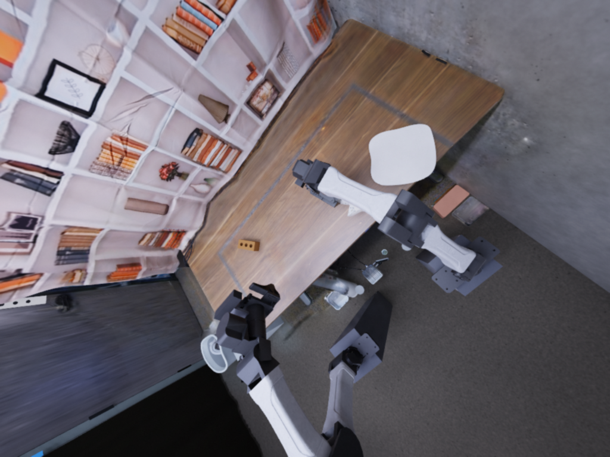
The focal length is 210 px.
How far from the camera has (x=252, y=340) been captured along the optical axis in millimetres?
497

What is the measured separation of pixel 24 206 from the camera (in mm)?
646

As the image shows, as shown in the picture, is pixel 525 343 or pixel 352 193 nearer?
pixel 352 193

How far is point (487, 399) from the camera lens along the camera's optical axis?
126.3 centimetres

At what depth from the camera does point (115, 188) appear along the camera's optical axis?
799 mm

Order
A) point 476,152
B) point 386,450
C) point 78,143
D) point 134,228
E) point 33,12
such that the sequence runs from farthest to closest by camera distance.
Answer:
point 386,450
point 476,152
point 134,228
point 78,143
point 33,12

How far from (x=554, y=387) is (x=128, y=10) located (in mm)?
2391

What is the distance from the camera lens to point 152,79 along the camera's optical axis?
637mm

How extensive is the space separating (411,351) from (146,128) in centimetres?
190.0

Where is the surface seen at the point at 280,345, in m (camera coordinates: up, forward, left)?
(-1.049, 1.879, 0.222)

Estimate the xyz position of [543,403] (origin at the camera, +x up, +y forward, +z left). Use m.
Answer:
(-0.971, 1.165, -1.325)

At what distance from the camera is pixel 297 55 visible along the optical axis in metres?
0.891

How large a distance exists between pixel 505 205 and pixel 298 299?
156.2 cm

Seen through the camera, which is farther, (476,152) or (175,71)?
(476,152)

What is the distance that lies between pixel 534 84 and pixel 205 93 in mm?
1041

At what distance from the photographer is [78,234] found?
0.820 m

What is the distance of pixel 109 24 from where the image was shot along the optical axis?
518mm
